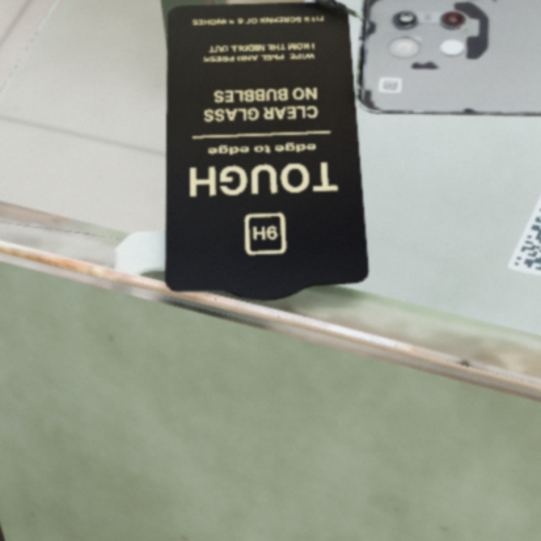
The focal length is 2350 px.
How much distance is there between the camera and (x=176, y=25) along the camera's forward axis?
0.917 meters

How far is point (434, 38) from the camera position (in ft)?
2.966

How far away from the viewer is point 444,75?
88.9 centimetres

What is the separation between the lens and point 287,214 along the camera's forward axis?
2.758ft

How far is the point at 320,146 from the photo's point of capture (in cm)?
86.5

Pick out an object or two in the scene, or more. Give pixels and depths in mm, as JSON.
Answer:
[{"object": "black screen guard card", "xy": [278, 144], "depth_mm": 866}]

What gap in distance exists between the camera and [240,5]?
92.4 centimetres

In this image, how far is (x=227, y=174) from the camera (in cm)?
85.6

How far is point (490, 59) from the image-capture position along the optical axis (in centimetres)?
89.4
